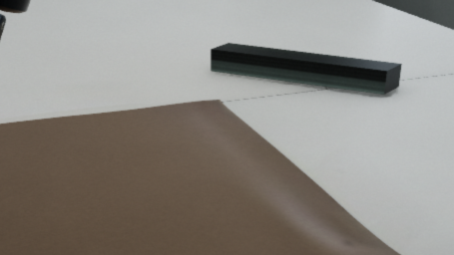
depth of the black bar at pixel (373, 80)
Answer in cm. Answer: The black bar at pixel (373, 80) sits about 101.5 centimeters away.
Next: overall length of the black bar at pixel (373, 80). Answer in cm. Answer: It comes to about 28.9 centimeters.
